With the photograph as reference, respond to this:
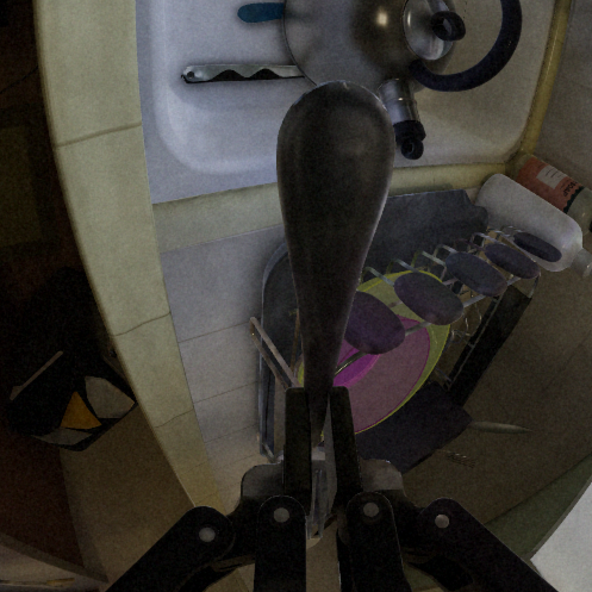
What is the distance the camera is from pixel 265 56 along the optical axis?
1.176 feet

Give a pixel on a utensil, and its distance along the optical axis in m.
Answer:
(259, 69), 0.359 m

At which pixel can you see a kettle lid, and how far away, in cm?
(436, 31), 27.1 cm

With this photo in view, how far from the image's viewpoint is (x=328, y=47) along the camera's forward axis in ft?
1.00

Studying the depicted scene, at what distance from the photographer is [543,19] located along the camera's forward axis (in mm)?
309

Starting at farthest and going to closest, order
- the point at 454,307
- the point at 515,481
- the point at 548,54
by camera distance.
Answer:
the point at 515,481, the point at 548,54, the point at 454,307

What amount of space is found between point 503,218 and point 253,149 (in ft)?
0.99

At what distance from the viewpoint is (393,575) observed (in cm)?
6.5

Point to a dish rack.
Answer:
(448, 222)

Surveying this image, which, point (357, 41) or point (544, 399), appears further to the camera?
point (544, 399)

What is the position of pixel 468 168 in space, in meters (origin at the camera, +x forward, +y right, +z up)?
(0.399, 0.210, 0.155)

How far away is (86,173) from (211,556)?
0.21m

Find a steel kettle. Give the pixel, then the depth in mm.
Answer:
(366, 42), 284 mm

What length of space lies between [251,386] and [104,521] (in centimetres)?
101.5

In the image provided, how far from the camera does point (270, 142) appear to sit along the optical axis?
30.4 cm

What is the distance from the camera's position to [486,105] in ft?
1.42

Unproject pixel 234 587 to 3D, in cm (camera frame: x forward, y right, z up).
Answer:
(87.2, -18.1, -88.9)

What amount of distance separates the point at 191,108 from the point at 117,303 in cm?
20.9

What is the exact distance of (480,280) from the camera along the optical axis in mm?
271

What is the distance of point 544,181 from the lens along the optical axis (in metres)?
0.38

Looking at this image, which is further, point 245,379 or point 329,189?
point 245,379
